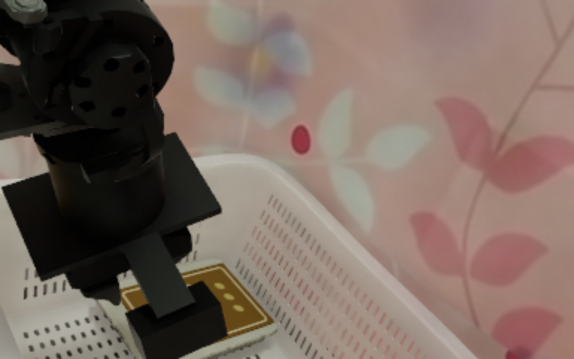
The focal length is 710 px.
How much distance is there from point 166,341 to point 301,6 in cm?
31.1

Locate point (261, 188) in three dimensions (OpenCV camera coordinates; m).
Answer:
(-0.020, 0.008, 0.609)

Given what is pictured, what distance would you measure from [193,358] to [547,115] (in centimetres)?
29.7

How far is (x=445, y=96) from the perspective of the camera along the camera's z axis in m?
0.472

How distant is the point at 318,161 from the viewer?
22.37 inches

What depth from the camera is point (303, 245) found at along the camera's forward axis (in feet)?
1.841

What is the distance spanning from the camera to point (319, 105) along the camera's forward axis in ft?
1.841

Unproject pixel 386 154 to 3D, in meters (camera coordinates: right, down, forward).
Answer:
(0.074, -0.019, 0.520)

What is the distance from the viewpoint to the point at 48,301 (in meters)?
0.558

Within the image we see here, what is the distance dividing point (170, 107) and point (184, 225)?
236mm

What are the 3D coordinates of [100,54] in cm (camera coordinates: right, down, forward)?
(-7.3, -4.9, 29.4)

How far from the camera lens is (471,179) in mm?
462

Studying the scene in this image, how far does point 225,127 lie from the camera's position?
0.647 m

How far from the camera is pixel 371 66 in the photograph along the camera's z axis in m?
0.517

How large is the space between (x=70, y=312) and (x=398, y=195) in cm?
26.5

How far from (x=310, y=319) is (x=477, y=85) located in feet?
0.722

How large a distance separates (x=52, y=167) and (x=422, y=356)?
0.843 ft

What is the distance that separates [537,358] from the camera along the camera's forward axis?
445 mm
